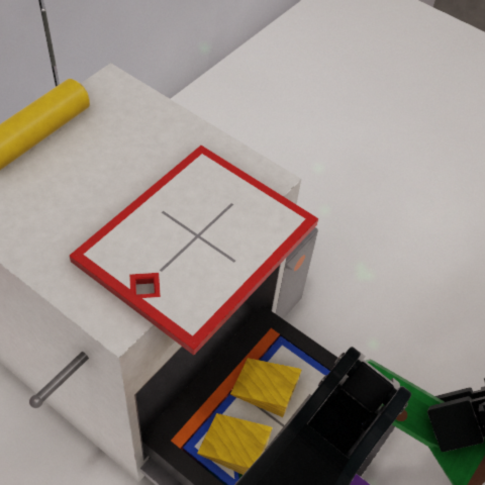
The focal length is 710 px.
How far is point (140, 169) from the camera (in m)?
0.39
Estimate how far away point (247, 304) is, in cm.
51.2
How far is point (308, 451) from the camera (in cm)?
20.0
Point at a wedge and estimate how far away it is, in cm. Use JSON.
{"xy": [276, 385], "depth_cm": 44.2}
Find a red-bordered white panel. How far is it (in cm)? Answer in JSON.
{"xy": [159, 240], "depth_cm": 35.5}
